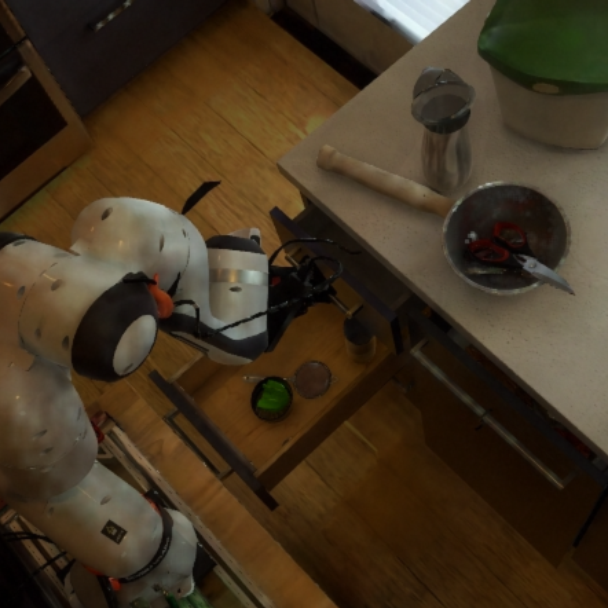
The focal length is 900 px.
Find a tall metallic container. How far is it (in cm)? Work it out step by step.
Pixel: (453, 153)
Edges: (420, 149), (472, 149)
Span in the image = 472 - 420 = 52 px
Real span ≈ 8.4 cm
Distance from the camera = focal length · real span / span in the image = 900 · 8.4 / 52 = 145.4 cm
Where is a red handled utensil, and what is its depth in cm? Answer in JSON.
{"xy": [553, 278], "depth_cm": 133.7}
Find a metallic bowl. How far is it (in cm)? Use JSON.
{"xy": [479, 220], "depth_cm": 146.8}
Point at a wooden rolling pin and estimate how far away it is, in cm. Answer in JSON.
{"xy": [405, 193], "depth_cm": 149.0}
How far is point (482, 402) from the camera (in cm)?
151.6
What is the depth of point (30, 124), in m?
2.506
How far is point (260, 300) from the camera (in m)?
1.279
